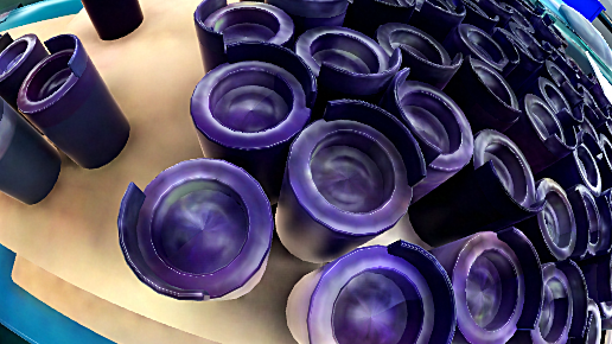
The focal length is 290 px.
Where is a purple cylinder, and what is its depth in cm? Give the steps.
Location: (377, 174)
Endpoints: (293, 140), (391, 228)
Size in the image = √((391 - 293)² + (228 - 140)²) = 132 px
True size ≈ 2.9 cm
Depth = focal length × true size / size in the image = 290 × 2.9 / 132 = 6.4 cm
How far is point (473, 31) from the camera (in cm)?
8.7
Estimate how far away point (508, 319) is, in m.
0.053
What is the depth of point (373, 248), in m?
0.057
